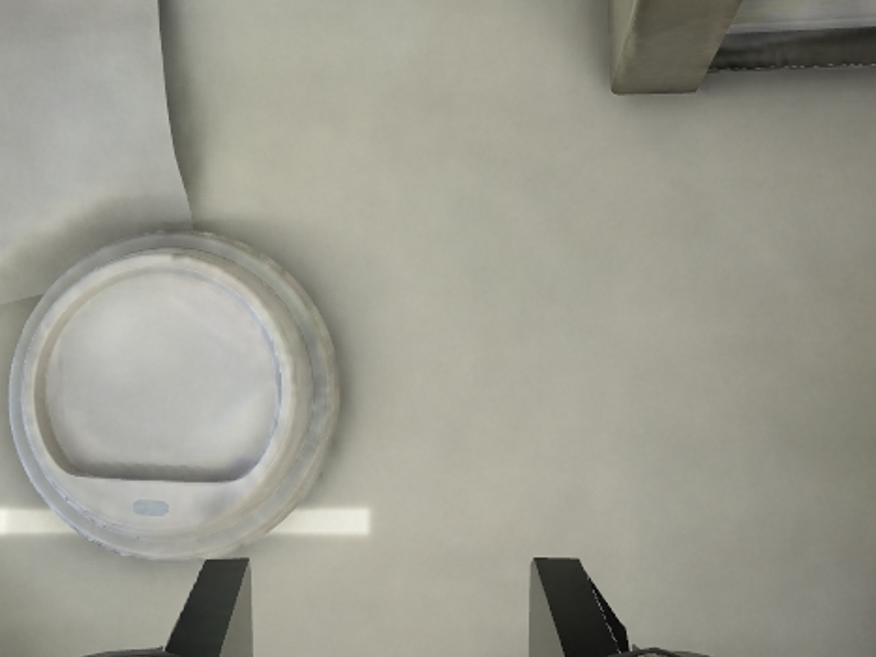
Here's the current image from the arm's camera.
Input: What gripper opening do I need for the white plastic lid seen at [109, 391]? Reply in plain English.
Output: The estimated width of the white plastic lid seen at [109, 391] is 9.1cm.
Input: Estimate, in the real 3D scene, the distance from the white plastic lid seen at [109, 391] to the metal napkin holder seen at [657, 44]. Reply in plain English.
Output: Going straight from the white plastic lid seen at [109, 391] to the metal napkin holder seen at [657, 44] covers 16.8cm.
